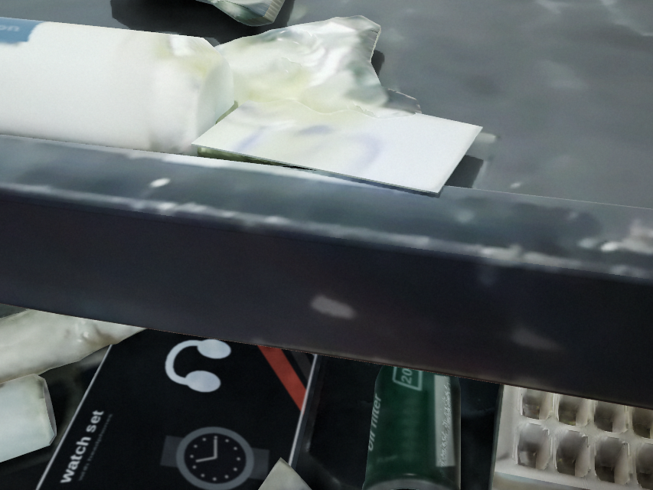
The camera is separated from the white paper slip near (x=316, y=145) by 21.9 centimeters.
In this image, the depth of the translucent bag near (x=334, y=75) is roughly 25.7 centimeters.
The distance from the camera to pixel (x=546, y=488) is 52.3 centimeters.
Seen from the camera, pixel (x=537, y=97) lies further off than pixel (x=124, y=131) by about 5.5 centimeters.
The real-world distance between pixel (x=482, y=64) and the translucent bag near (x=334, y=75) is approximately 7.2 centimeters.
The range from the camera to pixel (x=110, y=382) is 71.1 centimeters.
